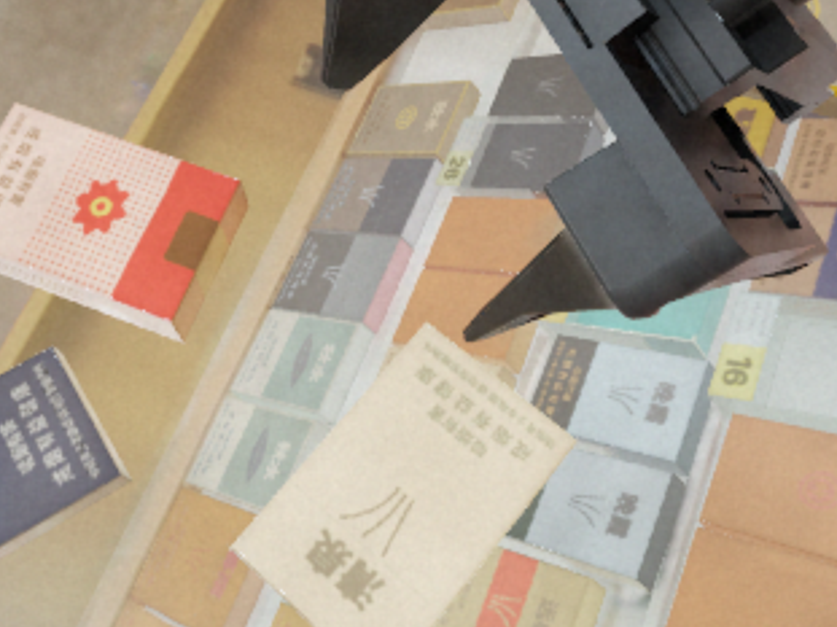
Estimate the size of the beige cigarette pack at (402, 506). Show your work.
Real size ≈ 8.9 cm
Edge pixels: (306, 619), (507, 384)
Size in the image = √((507 − 306)² + (619 − 384)²) = 309 px
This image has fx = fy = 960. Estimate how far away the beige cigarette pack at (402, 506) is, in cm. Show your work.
Distance from the camera = focal length × real size ÷ size in the image = 960 × 8.9 ÷ 309 = 27.7 cm
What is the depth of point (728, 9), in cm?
11.8
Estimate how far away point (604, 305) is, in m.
0.159
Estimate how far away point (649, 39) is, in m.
0.123
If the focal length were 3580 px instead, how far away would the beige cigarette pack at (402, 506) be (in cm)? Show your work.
Distance from the camera = focal length × real size ÷ size in the image = 3580 × 8.9 ÷ 309 = 103.1 cm
